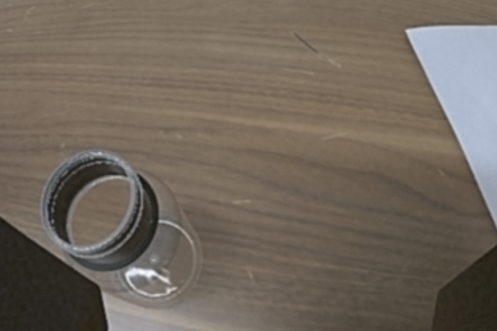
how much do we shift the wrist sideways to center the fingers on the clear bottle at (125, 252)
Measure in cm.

4.5 left

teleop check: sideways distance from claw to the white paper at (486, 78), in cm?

12.8 right

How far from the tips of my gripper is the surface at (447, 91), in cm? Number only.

19.4

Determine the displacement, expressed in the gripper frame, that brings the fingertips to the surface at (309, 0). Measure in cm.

1.7 right; 10.7 up; 20.4 forward

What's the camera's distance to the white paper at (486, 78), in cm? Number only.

23.2

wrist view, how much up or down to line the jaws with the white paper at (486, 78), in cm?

5.6 up

